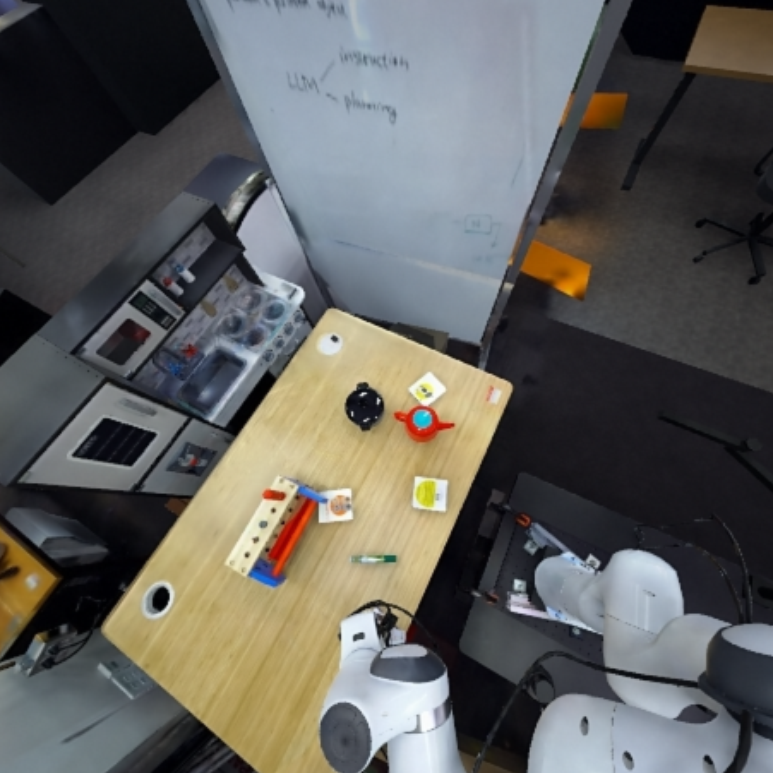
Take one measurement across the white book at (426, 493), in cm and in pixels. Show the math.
True span ≈ 10.1 cm
Edge pixels: (413, 491), (447, 496)
Apparent span = √((447 - 413)² + (496 - 491)²) = 34 px
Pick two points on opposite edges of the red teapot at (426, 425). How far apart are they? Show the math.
True span ≈ 10.7 cm
Edge pixels: (415, 406), (433, 437)
Apparent span = √((433 - 415)² + (437 - 406)²) = 36 px
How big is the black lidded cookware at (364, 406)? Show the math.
True span ≈ 12.1 cm
Edge pixels: (364, 387), (364, 424)
Apparent span = 424 - 387 = 37 px
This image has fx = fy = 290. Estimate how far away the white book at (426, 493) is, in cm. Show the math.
Distance = focal length · true span / apparent span = 290 · 10.1 / 34 = 86.1 cm
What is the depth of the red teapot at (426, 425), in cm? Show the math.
Distance = focal length · true span / apparent span = 290 · 10.7 / 36 = 86.2 cm
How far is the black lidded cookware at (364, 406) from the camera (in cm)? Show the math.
Distance = focal length · true span / apparent span = 290 · 12.1 / 37 = 94.8 cm
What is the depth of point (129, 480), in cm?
88.9
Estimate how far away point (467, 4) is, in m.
0.664
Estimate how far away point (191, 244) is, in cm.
101.5
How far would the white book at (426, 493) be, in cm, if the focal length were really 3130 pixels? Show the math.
Distance = focal length · true span / apparent span = 3130 · 10.1 / 34 = 929.8 cm
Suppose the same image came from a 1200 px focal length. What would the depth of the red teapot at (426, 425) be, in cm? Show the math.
Distance = focal length · true span / apparent span = 1200 · 10.7 / 36 = 356.7 cm
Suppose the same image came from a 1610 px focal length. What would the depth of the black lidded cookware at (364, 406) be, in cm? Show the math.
Distance = focal length · true span / apparent span = 1610 · 12.1 / 37 = 526.5 cm
